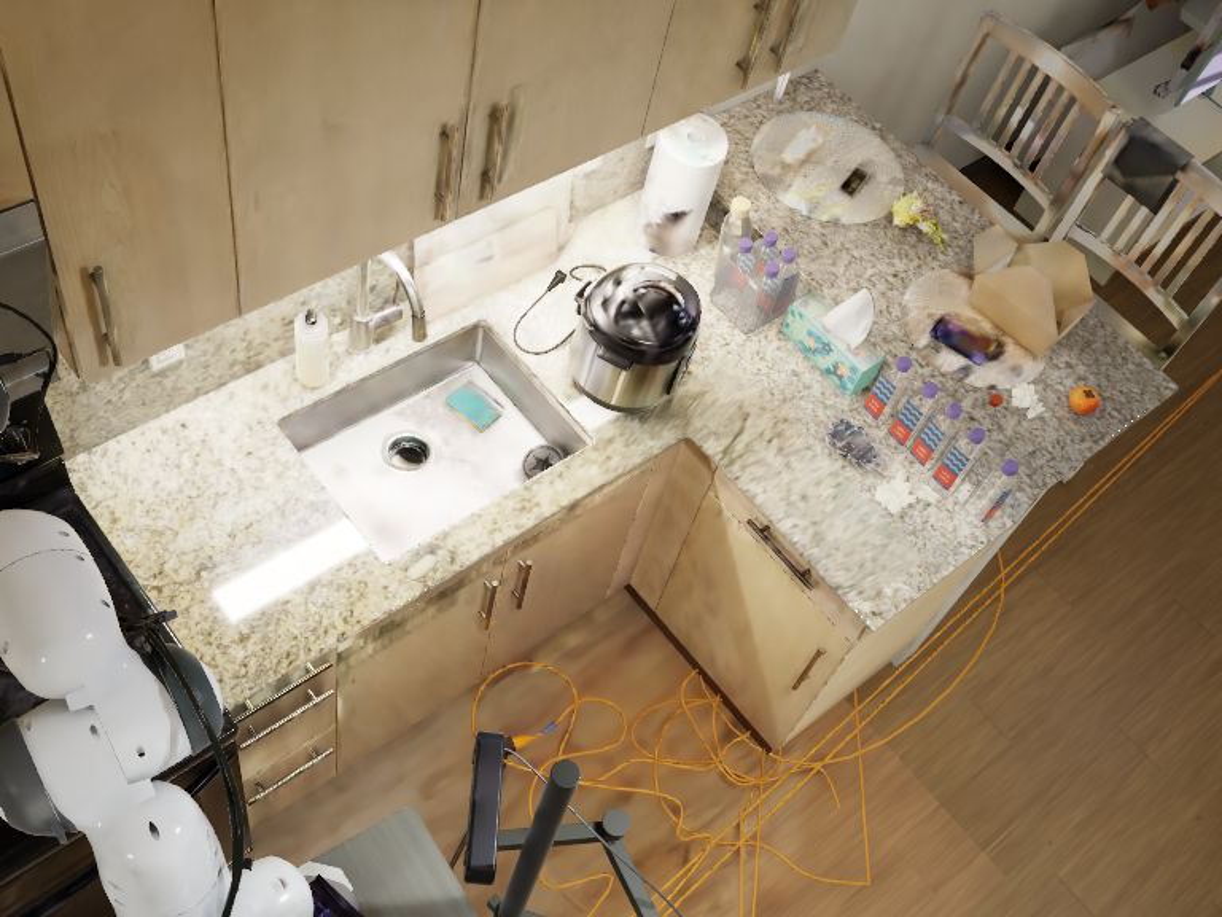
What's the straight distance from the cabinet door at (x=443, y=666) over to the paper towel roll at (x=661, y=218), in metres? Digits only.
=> 1.12
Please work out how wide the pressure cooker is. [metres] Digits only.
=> 0.26
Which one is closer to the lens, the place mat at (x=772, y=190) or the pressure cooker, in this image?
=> pressure cooker
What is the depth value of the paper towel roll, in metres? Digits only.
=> 2.99
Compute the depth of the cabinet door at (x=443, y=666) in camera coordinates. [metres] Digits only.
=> 2.95
